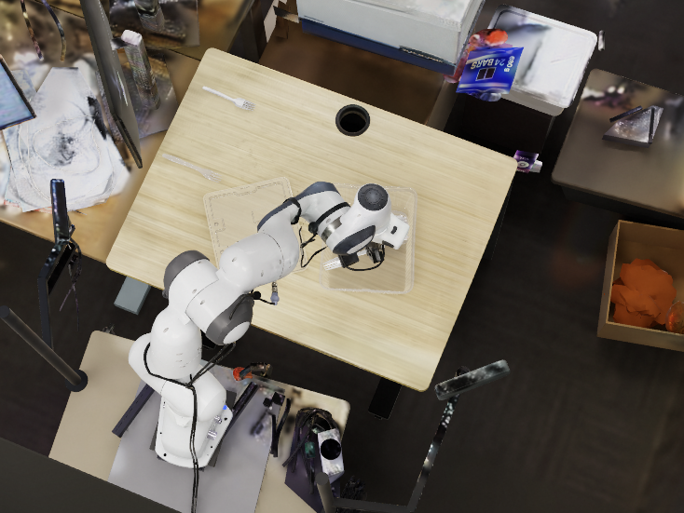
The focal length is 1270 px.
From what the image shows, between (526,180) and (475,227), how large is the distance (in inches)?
41.44

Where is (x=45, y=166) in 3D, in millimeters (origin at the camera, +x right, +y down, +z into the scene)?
(-836, -255, 3575)

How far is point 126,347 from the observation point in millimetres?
3333

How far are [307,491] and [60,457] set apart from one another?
25.19 inches

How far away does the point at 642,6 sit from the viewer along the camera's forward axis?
14.787 ft

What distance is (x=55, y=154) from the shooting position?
358.6 centimetres

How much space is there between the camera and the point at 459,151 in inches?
133.18

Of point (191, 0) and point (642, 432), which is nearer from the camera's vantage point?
point (191, 0)

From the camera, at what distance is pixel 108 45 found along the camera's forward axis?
3.196m

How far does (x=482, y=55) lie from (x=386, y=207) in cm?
111.4

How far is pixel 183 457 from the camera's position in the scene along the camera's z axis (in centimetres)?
317.0

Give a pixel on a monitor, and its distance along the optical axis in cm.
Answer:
[150,89], 350.4 cm

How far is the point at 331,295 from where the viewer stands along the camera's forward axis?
3.267 meters

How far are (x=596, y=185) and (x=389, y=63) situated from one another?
770 mm

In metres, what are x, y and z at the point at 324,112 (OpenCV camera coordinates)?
(-0.047, -0.390, 3.428)

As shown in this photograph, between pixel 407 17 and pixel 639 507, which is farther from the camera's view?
pixel 639 507

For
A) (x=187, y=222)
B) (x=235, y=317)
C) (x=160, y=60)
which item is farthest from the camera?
(x=160, y=60)

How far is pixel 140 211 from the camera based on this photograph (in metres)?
3.351
